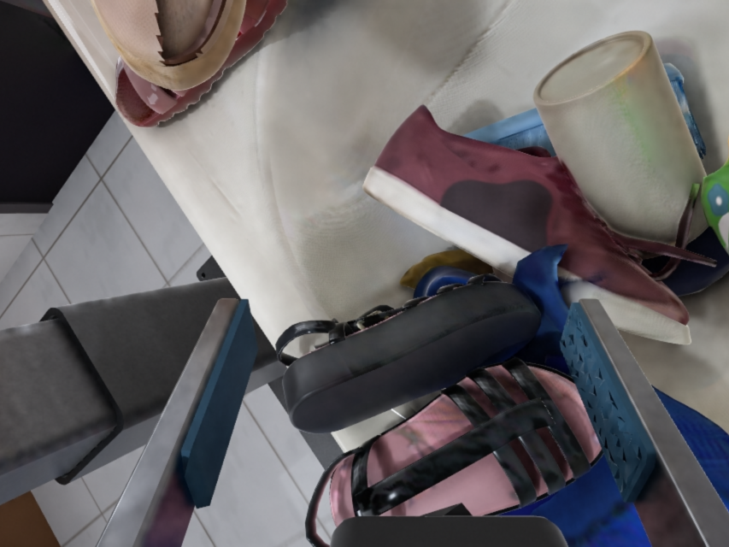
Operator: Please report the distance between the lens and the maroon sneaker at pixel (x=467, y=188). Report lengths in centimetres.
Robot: The camera is 35.0 cm from the maroon sneaker at pixel (x=467, y=188).
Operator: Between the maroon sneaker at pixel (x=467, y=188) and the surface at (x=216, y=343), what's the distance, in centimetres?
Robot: It comes to 25.6 cm.
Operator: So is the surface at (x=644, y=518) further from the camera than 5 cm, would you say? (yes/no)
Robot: yes
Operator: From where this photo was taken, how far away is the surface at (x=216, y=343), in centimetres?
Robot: Maybe 13.4 cm.
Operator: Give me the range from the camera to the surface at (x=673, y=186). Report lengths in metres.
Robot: Somewhere near 0.308 m.
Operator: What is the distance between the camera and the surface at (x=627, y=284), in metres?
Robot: I'd estimate 0.315 m.
